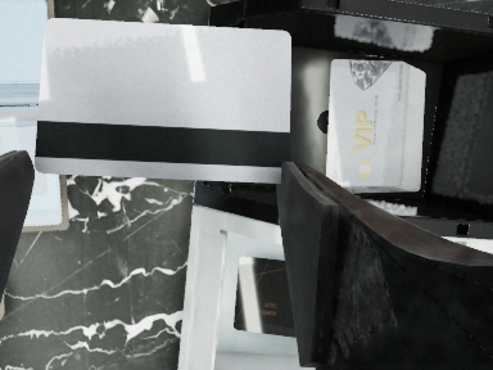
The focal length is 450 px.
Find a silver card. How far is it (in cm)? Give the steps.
Location: (356, 84)
Endpoints: (363, 186), (368, 60)
Size in pixels = √((368 − 363)² + (186 − 60)²) = 126 px
True size ≈ 8.6 cm
Distance from the camera = focal length × true size / size in pixels = 450 × 8.6 / 126 = 30.7 cm
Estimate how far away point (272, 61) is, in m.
0.156
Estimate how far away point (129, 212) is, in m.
0.308
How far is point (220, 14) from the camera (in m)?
0.264
